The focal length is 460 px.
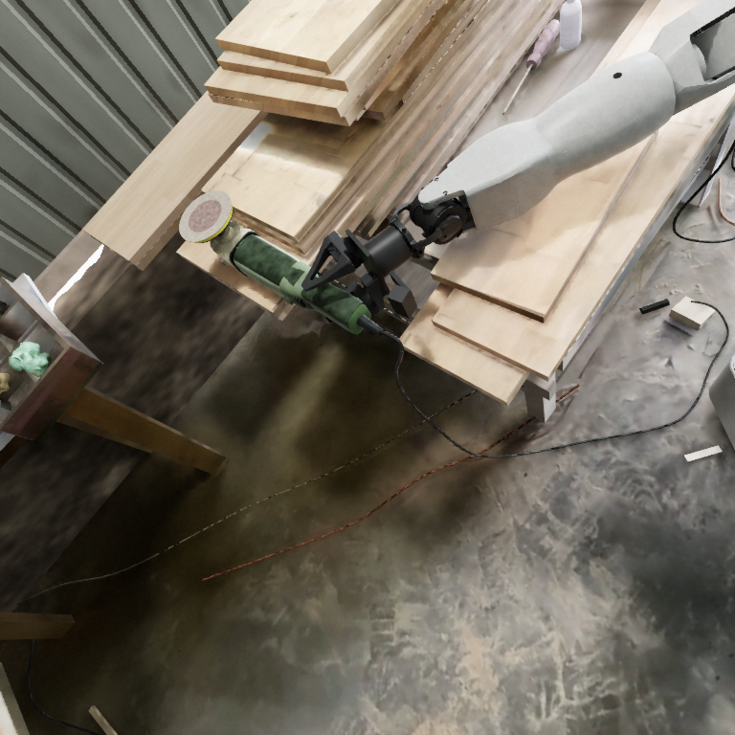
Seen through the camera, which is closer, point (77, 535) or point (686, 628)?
point (686, 628)

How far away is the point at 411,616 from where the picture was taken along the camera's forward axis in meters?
1.360

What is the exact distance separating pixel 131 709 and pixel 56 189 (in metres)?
1.712

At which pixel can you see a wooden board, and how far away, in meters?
(342,81), 0.659 meters

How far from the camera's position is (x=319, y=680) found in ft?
4.515

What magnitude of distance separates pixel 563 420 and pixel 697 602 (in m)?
0.550

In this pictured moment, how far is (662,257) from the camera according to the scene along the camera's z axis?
1.538m

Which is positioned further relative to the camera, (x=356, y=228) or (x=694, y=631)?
(x=694, y=631)

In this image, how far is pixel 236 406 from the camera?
6.268 ft

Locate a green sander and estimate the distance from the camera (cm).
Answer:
(326,300), 66.2 cm

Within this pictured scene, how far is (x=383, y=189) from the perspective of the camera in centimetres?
82.9

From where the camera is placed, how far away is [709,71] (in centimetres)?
58.5

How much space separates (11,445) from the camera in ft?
4.094

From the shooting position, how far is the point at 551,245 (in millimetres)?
692

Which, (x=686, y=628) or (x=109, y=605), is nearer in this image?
(x=686, y=628)

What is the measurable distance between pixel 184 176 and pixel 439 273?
644 mm

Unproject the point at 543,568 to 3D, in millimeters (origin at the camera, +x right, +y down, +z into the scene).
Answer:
(491, 563, 1293)

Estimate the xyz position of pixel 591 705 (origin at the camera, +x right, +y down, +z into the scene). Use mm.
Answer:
(553, 833, 1138)

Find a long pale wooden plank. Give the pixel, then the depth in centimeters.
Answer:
(657,174), 69.9 centimeters

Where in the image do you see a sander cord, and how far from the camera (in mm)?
(443, 434), 1060 mm

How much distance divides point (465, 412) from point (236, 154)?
104.2cm
